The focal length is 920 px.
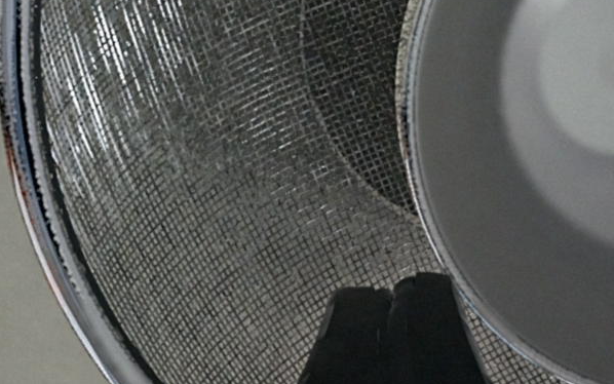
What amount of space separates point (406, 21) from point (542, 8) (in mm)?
54

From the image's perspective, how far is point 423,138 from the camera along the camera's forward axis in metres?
0.197

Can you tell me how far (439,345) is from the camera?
0.079 meters

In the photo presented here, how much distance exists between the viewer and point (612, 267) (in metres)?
0.224

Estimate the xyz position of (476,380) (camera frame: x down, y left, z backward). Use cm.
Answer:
(1.5, -1.4, -7.5)

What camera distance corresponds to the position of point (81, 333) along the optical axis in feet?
0.557

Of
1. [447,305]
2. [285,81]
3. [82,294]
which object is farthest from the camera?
[285,81]

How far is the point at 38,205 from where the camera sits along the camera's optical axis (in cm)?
16.2

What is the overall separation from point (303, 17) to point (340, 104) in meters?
0.023

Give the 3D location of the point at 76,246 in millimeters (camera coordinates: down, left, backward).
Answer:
(10, 41, -167)

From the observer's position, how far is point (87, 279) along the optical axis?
16.9 cm

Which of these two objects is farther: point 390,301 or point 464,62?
point 464,62

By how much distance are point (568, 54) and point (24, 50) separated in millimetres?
132

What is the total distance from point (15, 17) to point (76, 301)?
50 millimetres

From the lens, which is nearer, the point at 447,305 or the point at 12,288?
the point at 447,305

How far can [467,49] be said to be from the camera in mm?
213

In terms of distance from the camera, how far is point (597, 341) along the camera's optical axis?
0.206 m
